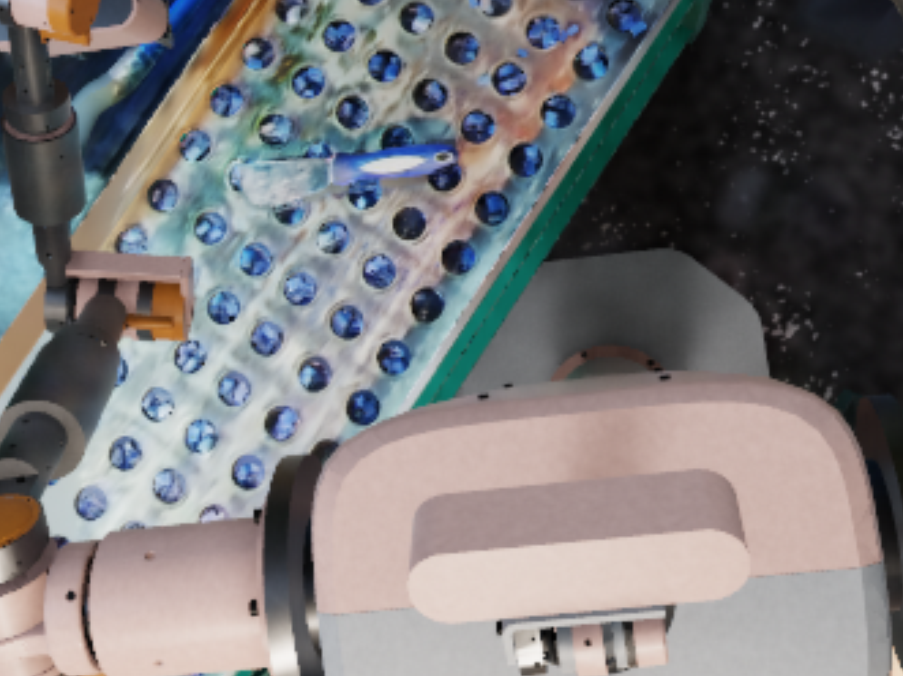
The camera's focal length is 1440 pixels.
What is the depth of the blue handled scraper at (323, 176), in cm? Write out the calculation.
True size ≈ 21.9 cm
Endpoints: (240, 186), (458, 161)
Size in pixels = √((458 - 240)² + (186 - 161)²) = 219 px
Distance = focal length × true size / size in pixels = 1440 × 21.9 / 219 = 144.0 cm
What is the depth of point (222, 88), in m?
1.451
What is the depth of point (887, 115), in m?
2.177
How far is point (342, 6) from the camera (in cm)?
143.5
